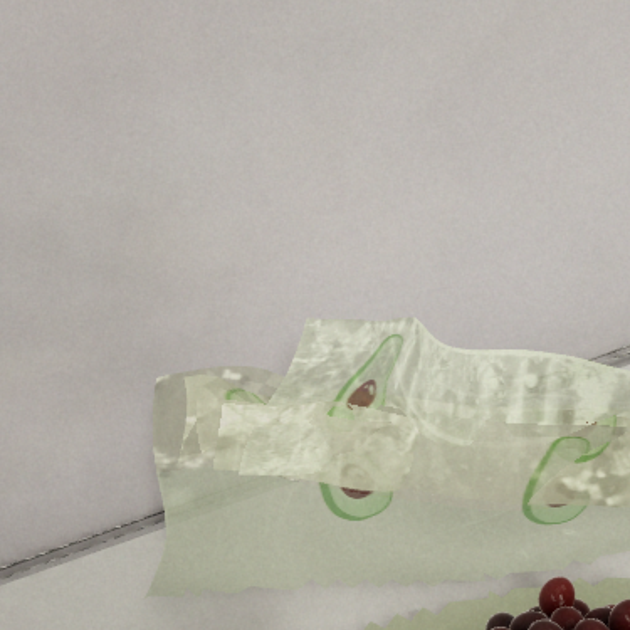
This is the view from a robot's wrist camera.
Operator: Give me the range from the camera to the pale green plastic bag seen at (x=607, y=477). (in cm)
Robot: 36.0 centimetres.
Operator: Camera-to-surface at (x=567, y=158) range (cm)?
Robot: 41.6 centimetres.
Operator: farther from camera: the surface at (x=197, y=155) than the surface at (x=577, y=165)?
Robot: No.
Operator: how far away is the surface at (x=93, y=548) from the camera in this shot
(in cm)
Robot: 46.7 centimetres.
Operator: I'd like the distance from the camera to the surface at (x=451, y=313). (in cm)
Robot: 45.9 centimetres.
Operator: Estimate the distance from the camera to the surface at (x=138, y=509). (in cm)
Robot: 47.4 centimetres.
